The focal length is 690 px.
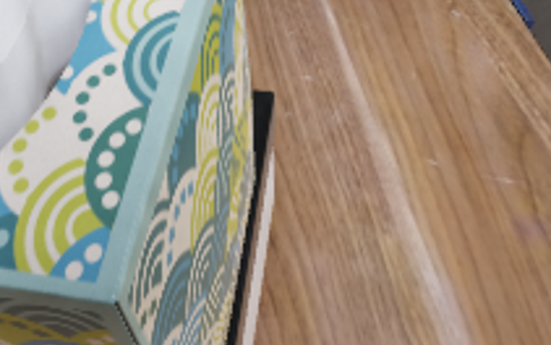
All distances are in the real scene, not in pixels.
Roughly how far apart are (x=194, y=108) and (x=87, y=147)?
2.8cm

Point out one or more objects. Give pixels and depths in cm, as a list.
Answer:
- tissue box (131, 275): 11.8 cm

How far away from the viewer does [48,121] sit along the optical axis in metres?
0.130

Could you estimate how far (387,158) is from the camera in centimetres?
38.6

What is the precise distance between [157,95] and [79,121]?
0.65 inches

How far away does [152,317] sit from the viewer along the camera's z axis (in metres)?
0.133

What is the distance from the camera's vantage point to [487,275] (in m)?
0.347

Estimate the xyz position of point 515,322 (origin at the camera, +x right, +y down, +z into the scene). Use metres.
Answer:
(0.105, 0.067, 0.333)

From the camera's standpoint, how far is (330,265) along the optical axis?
34.9 cm

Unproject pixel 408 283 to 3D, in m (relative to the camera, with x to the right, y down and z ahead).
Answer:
(0.061, 0.052, 0.344)

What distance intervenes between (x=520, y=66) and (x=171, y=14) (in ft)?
1.048

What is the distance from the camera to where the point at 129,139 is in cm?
12.9

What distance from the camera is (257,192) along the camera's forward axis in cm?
27.5

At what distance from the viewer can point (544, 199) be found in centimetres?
37.0
